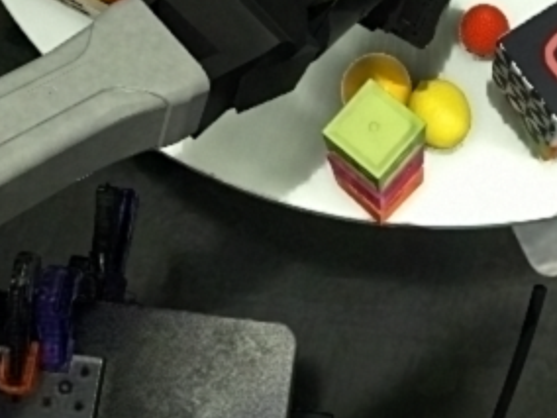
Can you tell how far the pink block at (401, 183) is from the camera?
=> 790 millimeters
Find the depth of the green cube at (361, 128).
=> 703 millimeters
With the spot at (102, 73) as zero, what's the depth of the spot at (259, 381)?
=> 316 millimeters
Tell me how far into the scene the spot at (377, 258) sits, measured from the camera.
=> 1581 millimeters
